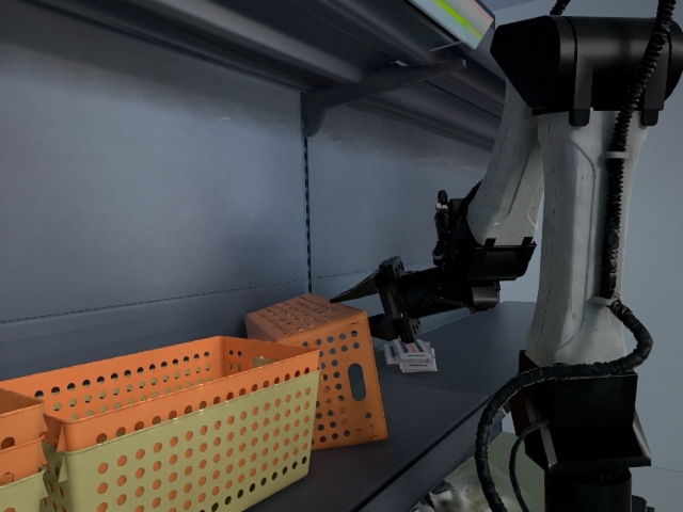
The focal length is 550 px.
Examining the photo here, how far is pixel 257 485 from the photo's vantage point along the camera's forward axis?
536 mm

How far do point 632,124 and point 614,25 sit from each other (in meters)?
0.07

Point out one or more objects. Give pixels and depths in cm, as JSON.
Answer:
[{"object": "pale yellow basket", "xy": [82, 491], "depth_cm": 39.0}, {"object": "flat striped rectangle", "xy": [412, 352], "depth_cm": 104.2}, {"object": "orange basket", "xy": [372, 399], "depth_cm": 68.7}]

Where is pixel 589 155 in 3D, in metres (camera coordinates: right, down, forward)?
(0.173, -0.070, 0.386)

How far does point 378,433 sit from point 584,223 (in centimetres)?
40.3

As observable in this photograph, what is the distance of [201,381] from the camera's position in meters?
0.67

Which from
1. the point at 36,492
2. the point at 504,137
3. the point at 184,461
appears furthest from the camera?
the point at 504,137

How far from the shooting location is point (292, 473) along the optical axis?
22.76 inches

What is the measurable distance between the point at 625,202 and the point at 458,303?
266mm

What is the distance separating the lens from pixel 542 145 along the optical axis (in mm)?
424

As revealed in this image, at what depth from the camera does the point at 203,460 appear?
480mm

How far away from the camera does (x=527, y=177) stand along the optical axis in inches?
20.14

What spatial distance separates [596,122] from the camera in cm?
38.2

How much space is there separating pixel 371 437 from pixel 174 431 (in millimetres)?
304

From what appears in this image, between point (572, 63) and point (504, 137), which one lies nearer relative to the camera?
point (572, 63)

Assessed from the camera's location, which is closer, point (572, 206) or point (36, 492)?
point (36, 492)

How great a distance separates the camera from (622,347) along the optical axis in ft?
1.37

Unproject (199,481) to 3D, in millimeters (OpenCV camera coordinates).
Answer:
(-123, 195, 478)
